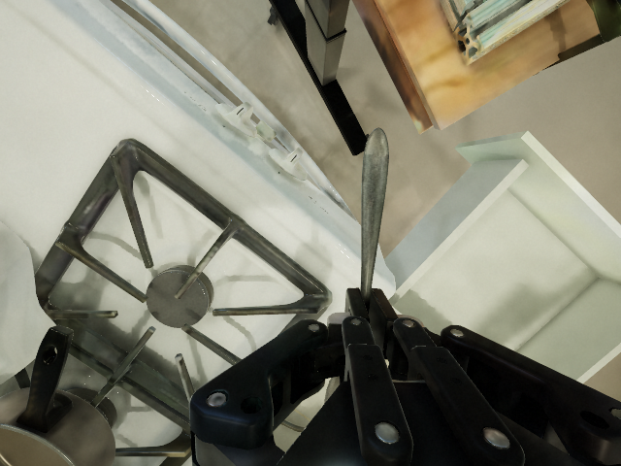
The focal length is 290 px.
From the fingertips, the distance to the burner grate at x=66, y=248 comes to 0.280 m.
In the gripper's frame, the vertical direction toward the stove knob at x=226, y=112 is up.
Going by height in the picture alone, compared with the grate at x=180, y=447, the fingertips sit higher.
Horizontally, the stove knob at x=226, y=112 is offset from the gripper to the left.
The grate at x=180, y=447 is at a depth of 0.335 m.
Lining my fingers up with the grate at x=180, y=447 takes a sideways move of 0.183 m left.
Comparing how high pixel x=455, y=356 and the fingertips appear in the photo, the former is lower.
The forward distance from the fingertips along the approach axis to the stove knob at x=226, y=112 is 0.176 m.
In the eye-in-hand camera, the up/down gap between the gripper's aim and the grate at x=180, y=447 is 0.240 m down.
